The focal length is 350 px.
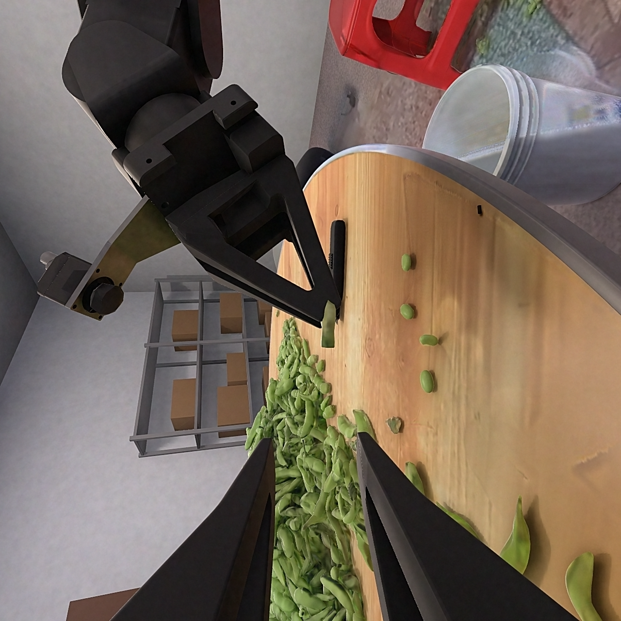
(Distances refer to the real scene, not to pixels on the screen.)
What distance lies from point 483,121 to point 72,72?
0.97 m

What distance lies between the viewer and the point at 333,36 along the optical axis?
1.29 meters

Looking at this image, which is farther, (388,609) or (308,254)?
(308,254)

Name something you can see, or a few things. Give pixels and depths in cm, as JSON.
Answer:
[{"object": "red plastic stool", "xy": [400, 58], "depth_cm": 122.5}, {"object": "green pod", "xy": [328, 333], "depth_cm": 16.7}]

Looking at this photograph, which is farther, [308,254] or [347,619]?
[347,619]

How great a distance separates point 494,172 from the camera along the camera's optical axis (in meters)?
0.68

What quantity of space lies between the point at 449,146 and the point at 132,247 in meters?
0.95

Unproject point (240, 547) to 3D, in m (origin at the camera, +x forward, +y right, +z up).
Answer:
(0.061, -0.012, -0.041)

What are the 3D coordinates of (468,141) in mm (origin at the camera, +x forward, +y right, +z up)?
(923, 416, 446)

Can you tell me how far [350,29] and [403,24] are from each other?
0.46 m

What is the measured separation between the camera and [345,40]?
1181mm

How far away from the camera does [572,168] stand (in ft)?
2.40

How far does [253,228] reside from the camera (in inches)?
7.09

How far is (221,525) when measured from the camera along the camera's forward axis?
66 mm

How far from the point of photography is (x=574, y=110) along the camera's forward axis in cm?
69.1

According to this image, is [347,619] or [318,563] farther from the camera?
[318,563]

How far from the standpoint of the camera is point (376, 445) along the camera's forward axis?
0.10 m

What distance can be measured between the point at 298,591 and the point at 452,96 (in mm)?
989
